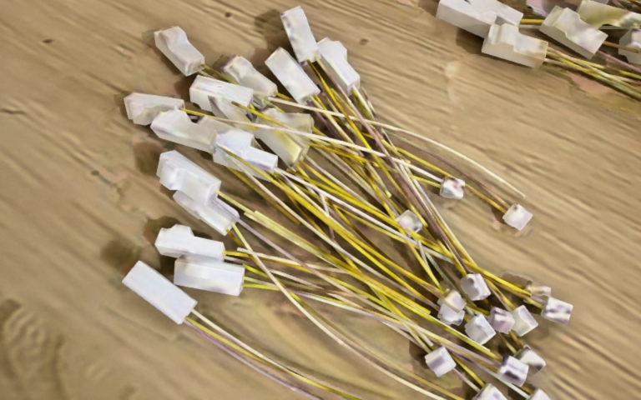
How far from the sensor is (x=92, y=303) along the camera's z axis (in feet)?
0.680

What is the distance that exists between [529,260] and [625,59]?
0.343 feet

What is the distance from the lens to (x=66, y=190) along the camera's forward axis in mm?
225

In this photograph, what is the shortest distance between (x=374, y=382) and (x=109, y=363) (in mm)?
101

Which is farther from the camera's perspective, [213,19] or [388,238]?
[213,19]

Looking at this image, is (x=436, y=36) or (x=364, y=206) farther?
(x=436, y=36)

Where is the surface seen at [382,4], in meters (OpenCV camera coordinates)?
(0.030, -0.093, 0.247)

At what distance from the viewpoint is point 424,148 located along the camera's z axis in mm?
218

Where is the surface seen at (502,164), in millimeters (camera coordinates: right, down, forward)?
(76, -15, 216)

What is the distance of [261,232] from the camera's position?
21.3 centimetres

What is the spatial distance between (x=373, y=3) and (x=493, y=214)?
116 millimetres

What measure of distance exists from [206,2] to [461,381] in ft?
0.676

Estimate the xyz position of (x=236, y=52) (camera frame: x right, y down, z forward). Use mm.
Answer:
(-39, -69, 243)

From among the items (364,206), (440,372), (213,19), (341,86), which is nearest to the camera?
(440,372)

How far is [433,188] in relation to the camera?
21.4cm

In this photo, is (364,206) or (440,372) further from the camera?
(364,206)

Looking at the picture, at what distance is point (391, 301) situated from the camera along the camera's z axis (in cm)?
20.0

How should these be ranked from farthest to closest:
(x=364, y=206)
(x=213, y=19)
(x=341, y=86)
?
(x=213, y=19), (x=341, y=86), (x=364, y=206)

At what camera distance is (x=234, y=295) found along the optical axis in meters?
0.197

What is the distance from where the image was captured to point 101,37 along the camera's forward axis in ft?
0.823

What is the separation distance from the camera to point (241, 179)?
22.1cm

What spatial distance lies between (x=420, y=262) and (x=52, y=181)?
16.2 centimetres

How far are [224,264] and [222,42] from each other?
110mm
